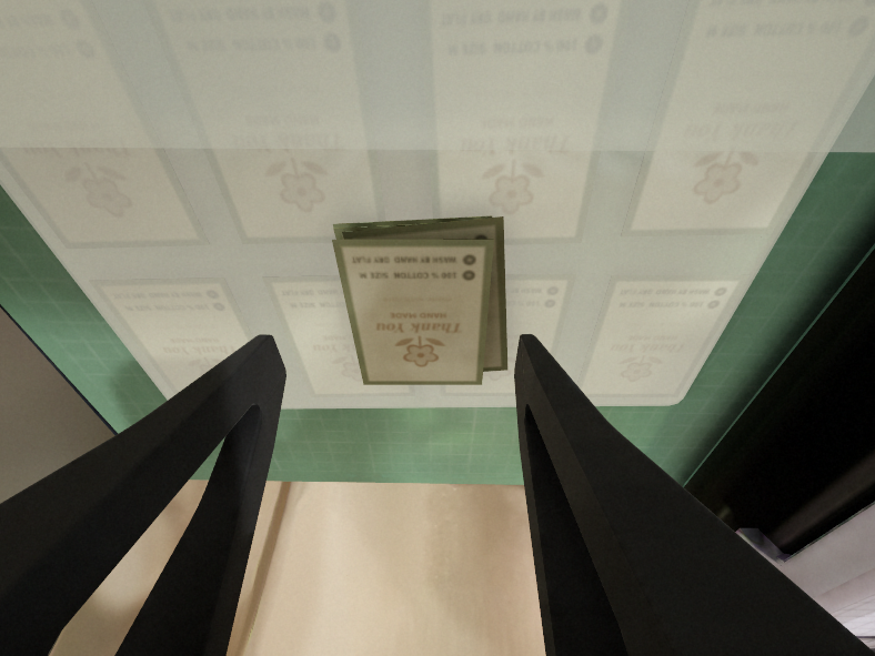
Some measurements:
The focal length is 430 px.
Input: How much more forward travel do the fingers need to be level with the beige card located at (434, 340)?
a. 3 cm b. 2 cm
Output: a
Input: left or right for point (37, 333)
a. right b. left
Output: b
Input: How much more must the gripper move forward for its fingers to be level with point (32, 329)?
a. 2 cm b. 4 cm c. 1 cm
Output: b
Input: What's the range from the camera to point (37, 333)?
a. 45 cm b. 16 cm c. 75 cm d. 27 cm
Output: b
